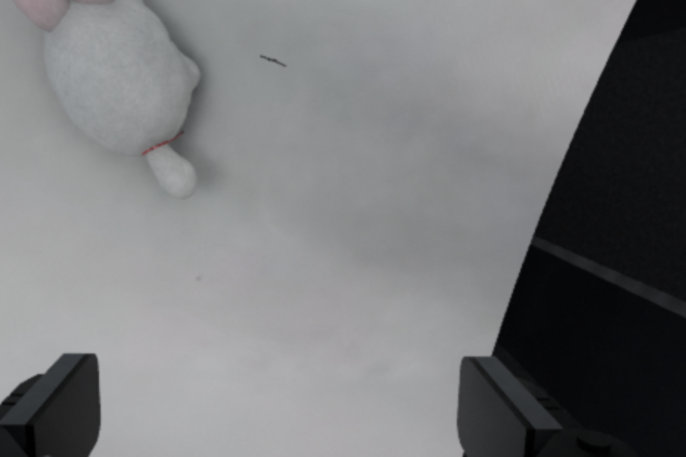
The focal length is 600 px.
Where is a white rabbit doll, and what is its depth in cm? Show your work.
Pixel: (145, 90)
Edge pixels: (60, 104), (162, 22)
Size in pixels = √((162 − 60)² + (104 − 22)²) = 131 px
Real size ≈ 7.7 cm
Depth = focal length × real size ÷ size in pixels = 600 × 7.7 ÷ 131 = 35.3 cm
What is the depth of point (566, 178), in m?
1.184
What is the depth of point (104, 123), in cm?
34.9
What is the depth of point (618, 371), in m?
0.569
